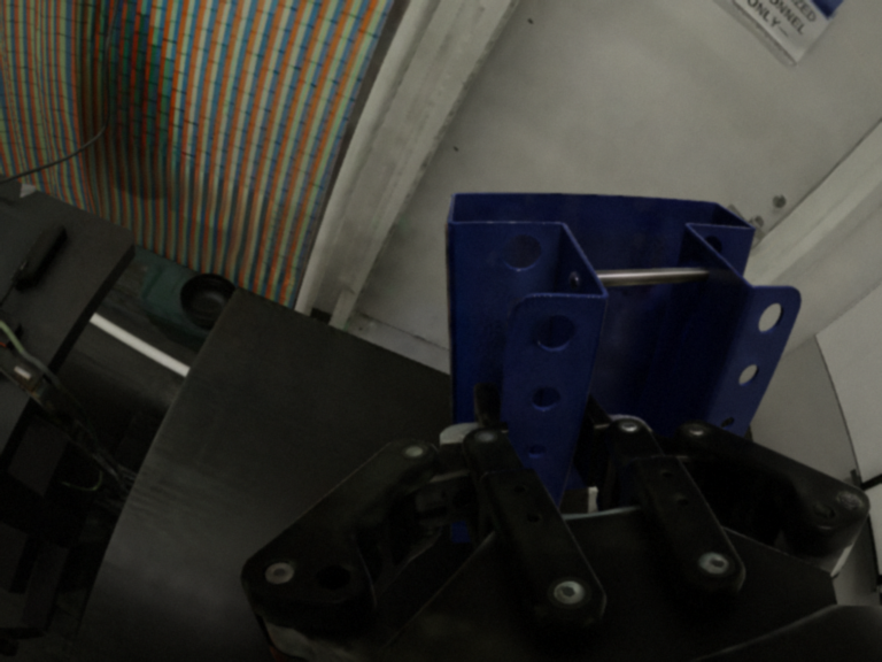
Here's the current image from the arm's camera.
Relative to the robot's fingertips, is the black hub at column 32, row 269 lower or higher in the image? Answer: higher
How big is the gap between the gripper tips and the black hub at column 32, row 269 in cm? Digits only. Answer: 44.4
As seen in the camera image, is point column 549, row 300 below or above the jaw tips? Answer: above
